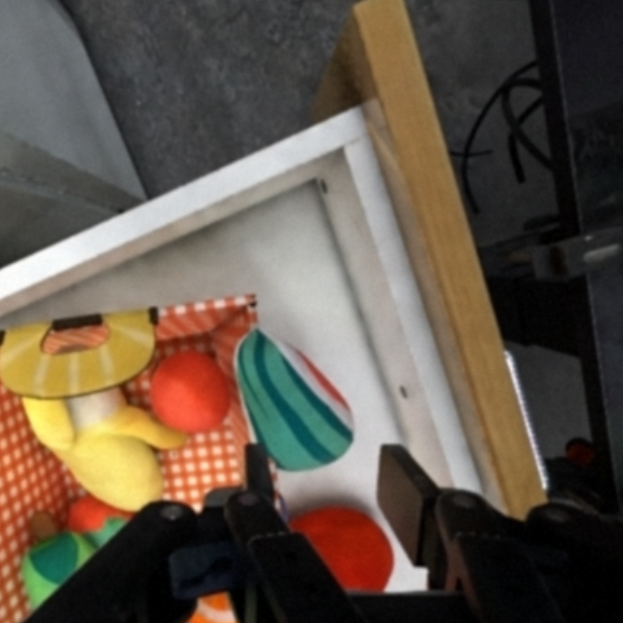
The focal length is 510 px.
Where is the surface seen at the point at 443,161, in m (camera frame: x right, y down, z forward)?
(0.049, -0.058, 0.237)

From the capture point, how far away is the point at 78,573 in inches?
3.30

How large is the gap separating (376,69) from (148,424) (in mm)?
220

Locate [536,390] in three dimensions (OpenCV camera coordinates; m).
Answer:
(0.444, 0.180, 1.170)

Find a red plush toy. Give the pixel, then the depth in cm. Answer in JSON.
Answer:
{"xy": [192, 374], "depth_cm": 29.7}

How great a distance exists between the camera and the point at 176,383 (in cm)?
29.1

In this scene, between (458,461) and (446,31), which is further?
(446,31)

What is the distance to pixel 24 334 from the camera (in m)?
0.23

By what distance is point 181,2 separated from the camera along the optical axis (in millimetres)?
1006

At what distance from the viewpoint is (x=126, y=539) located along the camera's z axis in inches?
3.80

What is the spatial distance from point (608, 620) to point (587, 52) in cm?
31.4

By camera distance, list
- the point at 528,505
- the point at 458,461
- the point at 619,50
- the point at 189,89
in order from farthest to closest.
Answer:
the point at 189,89 → the point at 619,50 → the point at 458,461 → the point at 528,505

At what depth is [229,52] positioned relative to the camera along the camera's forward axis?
40.39 inches

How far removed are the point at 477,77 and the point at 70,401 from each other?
3.365 feet

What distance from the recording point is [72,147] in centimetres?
53.6

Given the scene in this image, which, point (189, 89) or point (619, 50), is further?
point (189, 89)

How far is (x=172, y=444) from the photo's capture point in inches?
12.71

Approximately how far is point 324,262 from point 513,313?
1.174 feet
